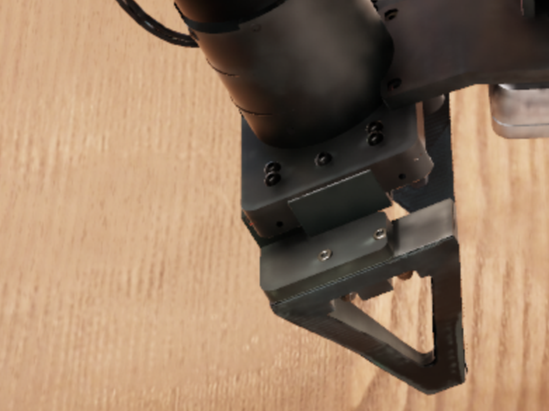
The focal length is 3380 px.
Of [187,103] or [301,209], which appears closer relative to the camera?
[301,209]

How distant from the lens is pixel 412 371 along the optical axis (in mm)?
1166

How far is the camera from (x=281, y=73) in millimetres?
1120

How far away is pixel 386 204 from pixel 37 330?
26.5 cm

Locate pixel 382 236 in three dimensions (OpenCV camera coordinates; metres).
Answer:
(0.036, 0.010, 1.115)

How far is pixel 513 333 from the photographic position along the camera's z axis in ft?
4.376

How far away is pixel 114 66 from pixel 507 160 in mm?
180

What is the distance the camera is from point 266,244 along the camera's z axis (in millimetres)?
1143

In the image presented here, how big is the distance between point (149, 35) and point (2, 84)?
6.9cm

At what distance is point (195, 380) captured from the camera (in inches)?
52.16

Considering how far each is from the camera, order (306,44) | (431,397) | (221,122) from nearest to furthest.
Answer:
(306,44)
(431,397)
(221,122)

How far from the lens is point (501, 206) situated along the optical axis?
1.385m

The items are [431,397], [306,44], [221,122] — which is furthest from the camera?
[221,122]

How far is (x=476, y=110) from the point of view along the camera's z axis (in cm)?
142.7

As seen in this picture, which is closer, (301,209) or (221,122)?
(301,209)

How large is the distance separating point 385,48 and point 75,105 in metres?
0.327

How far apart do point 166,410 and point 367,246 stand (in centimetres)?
22.1

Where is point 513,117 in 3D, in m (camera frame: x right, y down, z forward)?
(0.080, -0.030, 1.128)

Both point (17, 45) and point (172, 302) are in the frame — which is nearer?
point (172, 302)

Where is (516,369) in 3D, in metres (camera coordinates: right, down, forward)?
(0.094, 0.064, 1.320)

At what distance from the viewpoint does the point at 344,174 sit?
1.118 meters

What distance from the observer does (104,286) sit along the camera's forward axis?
1364mm
